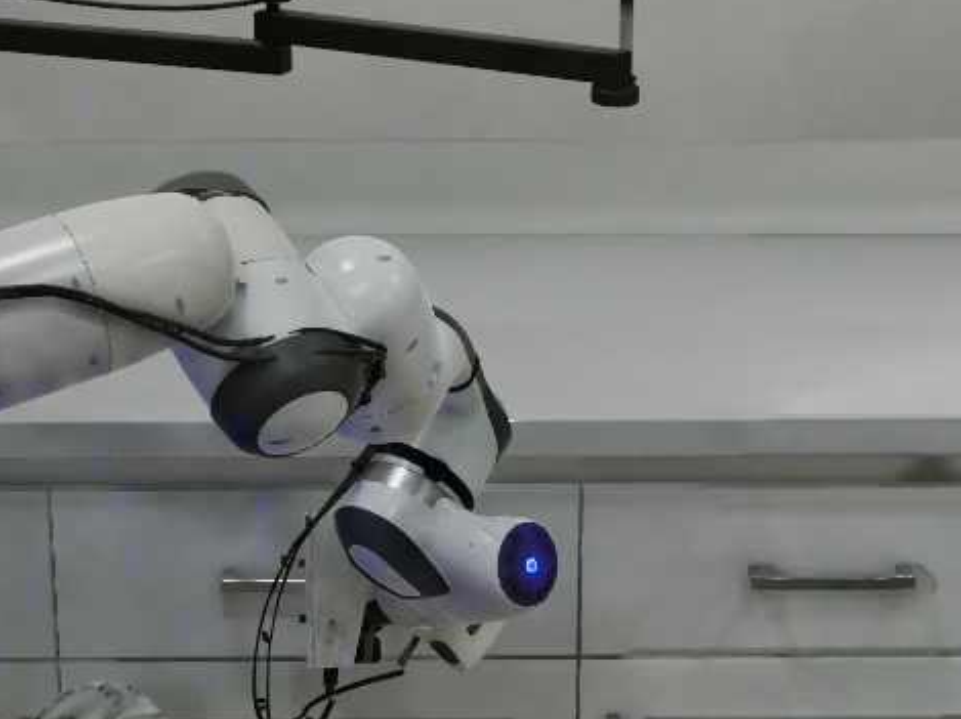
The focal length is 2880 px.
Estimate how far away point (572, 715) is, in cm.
269.5
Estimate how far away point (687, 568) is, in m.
2.646
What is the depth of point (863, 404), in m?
2.619
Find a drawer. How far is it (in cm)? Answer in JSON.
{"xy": [753, 560], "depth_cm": 264.5}
